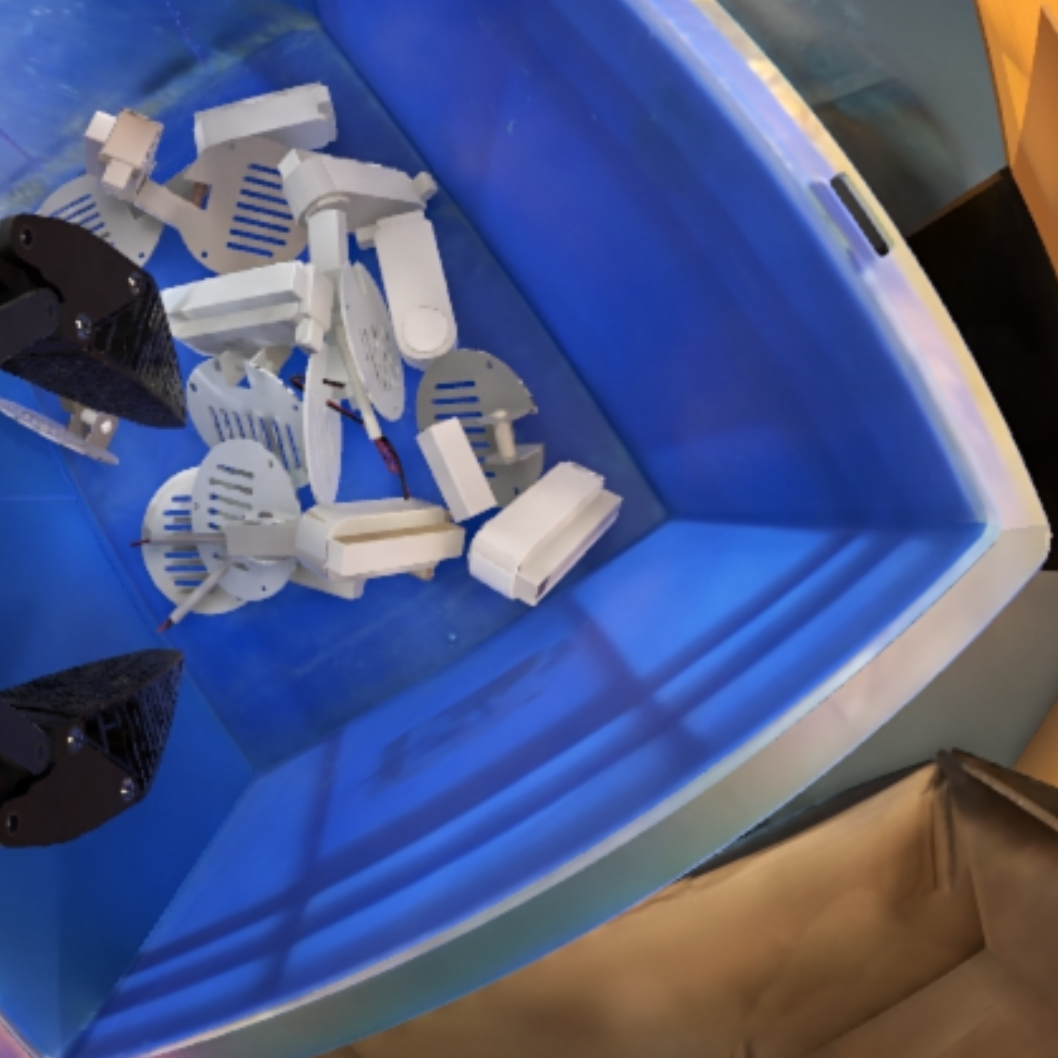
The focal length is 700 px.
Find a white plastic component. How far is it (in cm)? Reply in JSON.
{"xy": [422, 316], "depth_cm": 30.4}
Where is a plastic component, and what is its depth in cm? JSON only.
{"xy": [377, 531], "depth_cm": 28.4}
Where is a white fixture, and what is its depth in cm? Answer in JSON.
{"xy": [329, 367], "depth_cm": 29.9}
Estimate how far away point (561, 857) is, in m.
0.122
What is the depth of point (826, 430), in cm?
16.9
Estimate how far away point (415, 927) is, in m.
0.125
